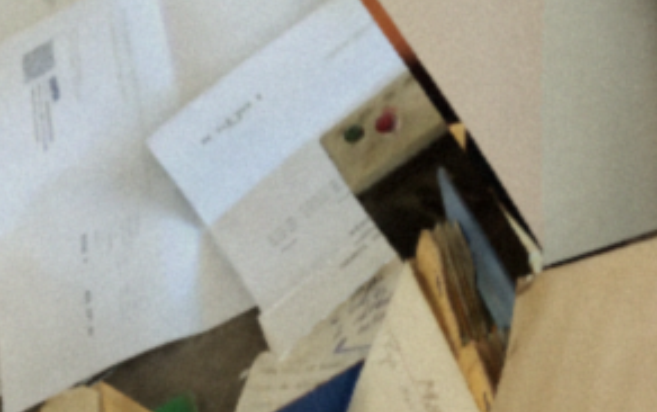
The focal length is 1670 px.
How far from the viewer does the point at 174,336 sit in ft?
2.18

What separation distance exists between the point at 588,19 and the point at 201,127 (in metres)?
0.29

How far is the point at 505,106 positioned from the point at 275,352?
277mm

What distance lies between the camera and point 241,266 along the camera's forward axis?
66.7cm

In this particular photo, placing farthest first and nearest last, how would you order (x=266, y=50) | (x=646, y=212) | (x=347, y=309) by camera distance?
(x=266, y=50) > (x=347, y=309) > (x=646, y=212)

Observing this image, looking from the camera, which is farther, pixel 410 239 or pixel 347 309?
pixel 347 309

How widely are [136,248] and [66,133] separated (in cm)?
8.5

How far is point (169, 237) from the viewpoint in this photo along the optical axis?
0.70 metres

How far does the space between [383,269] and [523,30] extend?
24.3cm

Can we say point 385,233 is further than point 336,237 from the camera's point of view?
No

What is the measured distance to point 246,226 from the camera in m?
0.68

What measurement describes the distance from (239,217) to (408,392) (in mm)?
232

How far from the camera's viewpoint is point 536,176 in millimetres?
368

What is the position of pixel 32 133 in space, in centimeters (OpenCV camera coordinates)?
(-13.6, -3.3, 76.3)

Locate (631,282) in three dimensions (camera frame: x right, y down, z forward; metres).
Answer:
(0.057, 0.014, 0.322)

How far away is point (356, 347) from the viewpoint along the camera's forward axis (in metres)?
0.61

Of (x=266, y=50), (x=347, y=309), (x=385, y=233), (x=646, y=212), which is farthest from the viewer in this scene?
(x=266, y=50)

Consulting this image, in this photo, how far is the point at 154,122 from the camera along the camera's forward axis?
74.1 cm

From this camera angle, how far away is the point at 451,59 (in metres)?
0.34

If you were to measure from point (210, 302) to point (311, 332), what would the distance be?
0.06 meters

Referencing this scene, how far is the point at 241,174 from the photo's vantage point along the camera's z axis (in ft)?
2.27

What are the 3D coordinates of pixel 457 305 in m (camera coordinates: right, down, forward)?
(0.034, 0.026, 0.444)
